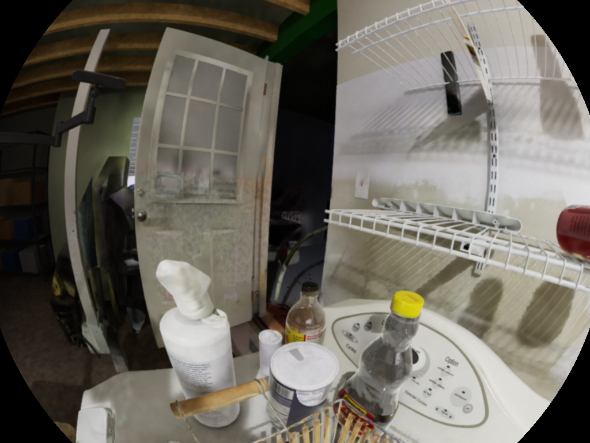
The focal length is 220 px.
> What depth would a depth sensor at the camera report for the bottle seen at 305,316? Give it in m.
0.331
> From the camera, how far is the light grey plastic rail seen at 451,211? Give it in m.
0.416
> Compute the norm of the vector from the light grey plastic rail seen at 451,211 to the slatted basket seen at 235,392. Give it in m.
0.534
> I'm trying to tell which is farther from the camera, the spot at pixel 408,57 or the slatted basket seen at 235,392.
spot at pixel 408,57
> Find the real distance, not the image one, between the bottle seen at 305,316 and the spot at pixel 279,58. Give it in m.
1.671
> Find the real distance, not the image one, between the spot at pixel 316,333 and the spot at pixel 408,57. Give it in m.
0.819
